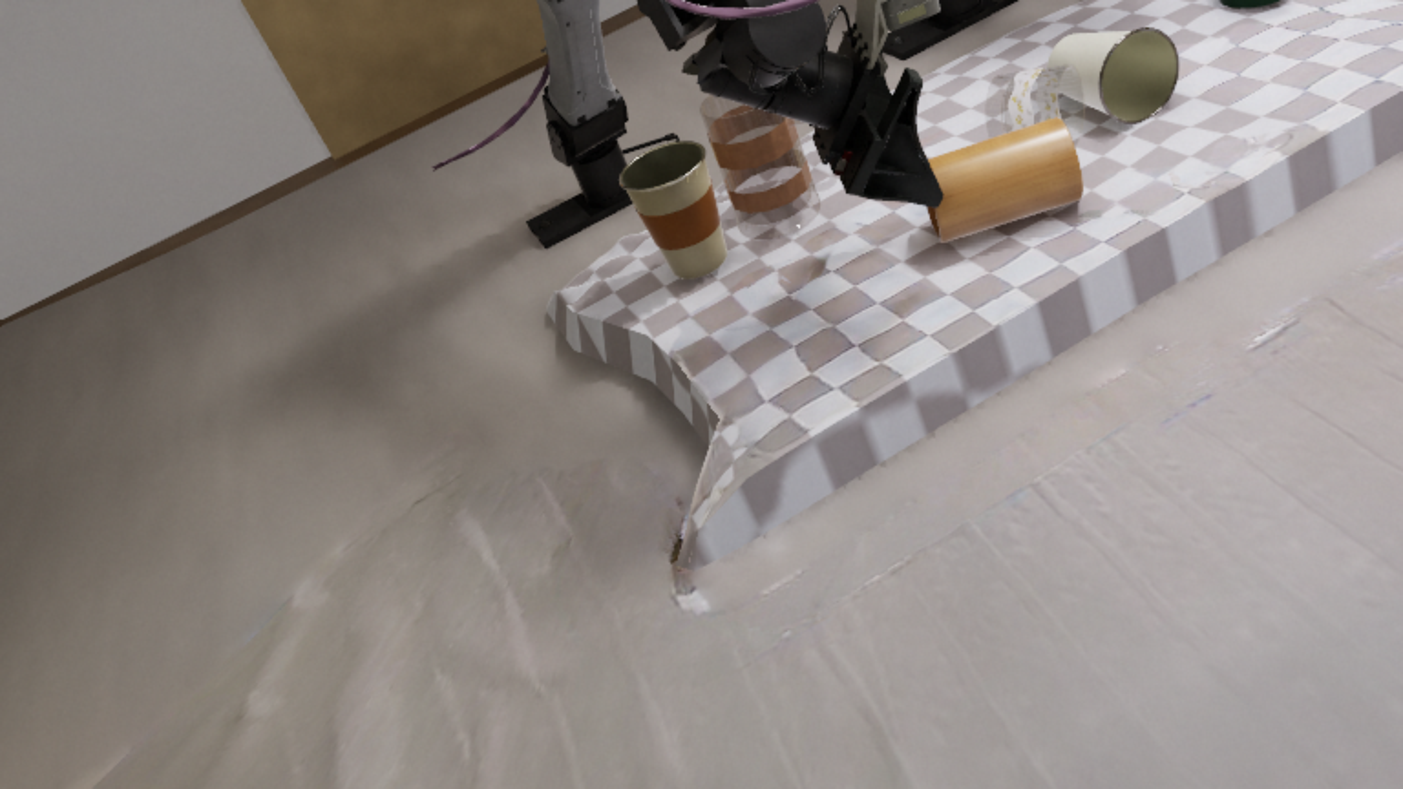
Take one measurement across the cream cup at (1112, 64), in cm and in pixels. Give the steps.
Actual size ≈ 7.8 cm
Opposite edges: (1110, 33), (1118, 122)
Apparent size = √((1118 − 1110)² + (122 − 33)²) = 89 px
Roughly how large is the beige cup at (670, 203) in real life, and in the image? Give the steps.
Actual size ≈ 12.6 cm
Opposite edges: (657, 146), (688, 279)
Apparent size = √((688 − 657)² + (279 − 146)²) = 137 px
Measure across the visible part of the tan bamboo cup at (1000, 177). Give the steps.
Actual size ≈ 7.1 cm
Opposite edges: (988, 139), (1014, 220)
Apparent size = √((1014 − 988)² + (220 − 139)²) = 85 px
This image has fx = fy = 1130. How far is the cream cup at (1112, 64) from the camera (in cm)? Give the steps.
Distance = focal length × actual size / apparent size = 1130 × 7.8 / 89 = 99.0 cm
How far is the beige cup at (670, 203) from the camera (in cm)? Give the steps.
Distance = focal length × actual size / apparent size = 1130 × 12.6 / 137 = 103.9 cm
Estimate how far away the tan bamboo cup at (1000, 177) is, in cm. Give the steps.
Distance = focal length × actual size / apparent size = 1130 × 7.1 / 85 = 94.4 cm
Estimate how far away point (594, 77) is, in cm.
118.5
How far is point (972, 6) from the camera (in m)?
1.399
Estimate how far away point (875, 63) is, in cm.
83.3
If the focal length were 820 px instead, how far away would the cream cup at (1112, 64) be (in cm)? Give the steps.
Distance = focal length × actual size / apparent size = 820 × 7.8 / 89 = 71.9 cm
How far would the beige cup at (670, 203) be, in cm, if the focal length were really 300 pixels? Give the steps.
Distance = focal length × actual size / apparent size = 300 × 12.6 / 137 = 27.6 cm
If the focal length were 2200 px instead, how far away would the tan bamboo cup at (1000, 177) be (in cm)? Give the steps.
Distance = focal length × actual size / apparent size = 2200 × 7.1 / 85 = 183.8 cm
